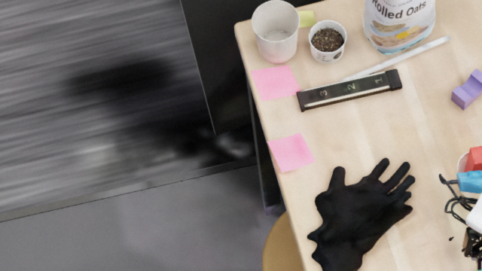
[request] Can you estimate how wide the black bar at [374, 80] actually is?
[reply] 0.05 m.
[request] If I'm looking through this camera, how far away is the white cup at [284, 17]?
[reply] 2.63 m.
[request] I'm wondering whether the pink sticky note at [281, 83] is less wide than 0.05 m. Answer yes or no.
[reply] No.
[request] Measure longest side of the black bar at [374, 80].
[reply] 0.22 m.
